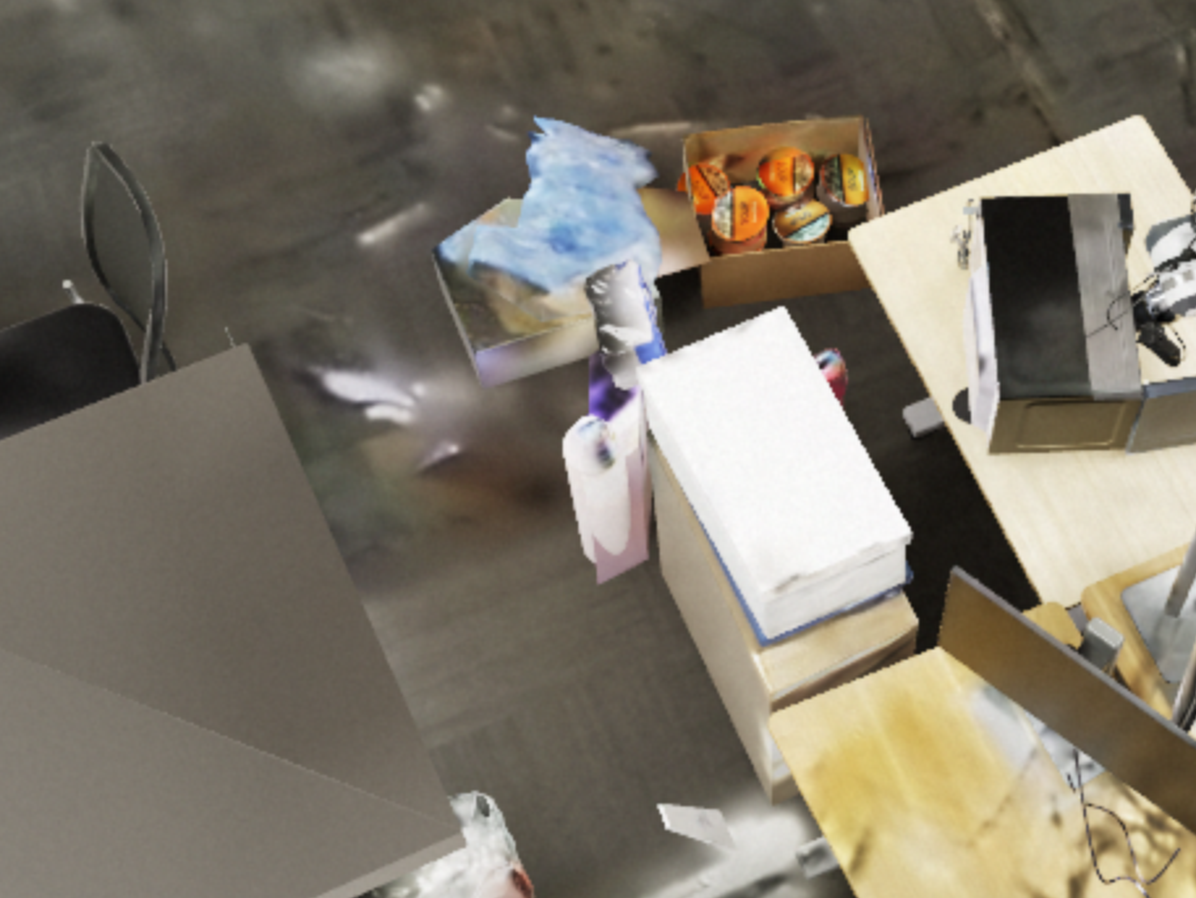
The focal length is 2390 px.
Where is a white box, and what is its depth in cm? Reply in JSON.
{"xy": [765, 467], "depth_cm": 425.7}
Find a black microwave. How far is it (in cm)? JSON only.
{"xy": [1071, 250], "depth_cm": 453.6}
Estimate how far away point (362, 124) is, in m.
5.71
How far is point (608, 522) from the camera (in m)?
5.02
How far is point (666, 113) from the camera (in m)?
5.74
